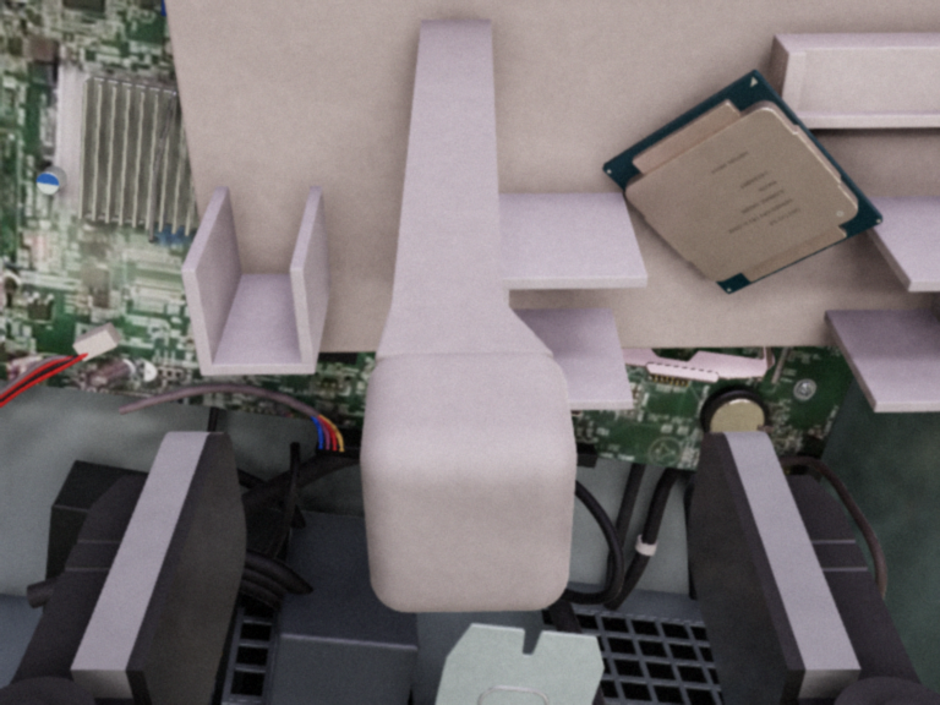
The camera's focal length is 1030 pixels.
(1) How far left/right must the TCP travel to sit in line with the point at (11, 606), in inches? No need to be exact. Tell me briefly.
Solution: 7in to the left or so.
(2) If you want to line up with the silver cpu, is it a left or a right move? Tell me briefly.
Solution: From what I can see, right.
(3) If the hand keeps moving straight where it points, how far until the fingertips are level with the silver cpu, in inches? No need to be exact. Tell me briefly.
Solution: Still 5in.
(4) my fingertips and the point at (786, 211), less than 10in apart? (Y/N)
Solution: Y.
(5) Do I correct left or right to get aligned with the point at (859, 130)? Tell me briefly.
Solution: Going by the photo, right.
